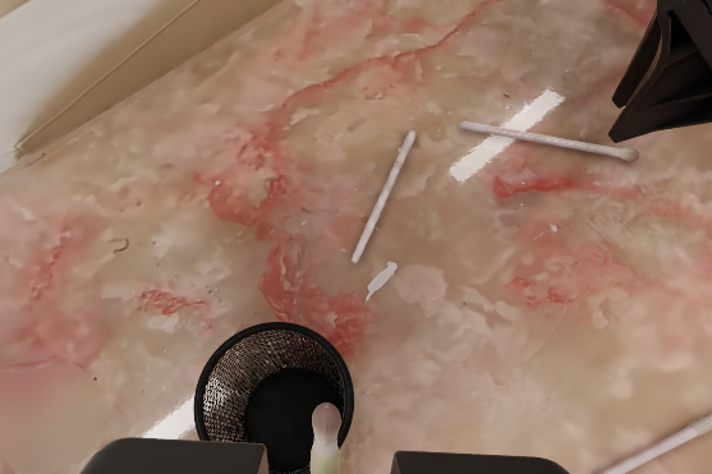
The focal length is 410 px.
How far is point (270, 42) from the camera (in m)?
0.475
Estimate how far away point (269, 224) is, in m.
0.380
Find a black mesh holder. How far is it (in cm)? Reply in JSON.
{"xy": [283, 395], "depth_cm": 31.6}
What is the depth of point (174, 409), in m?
0.321
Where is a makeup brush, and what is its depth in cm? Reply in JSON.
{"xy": [321, 463], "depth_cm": 12.6}
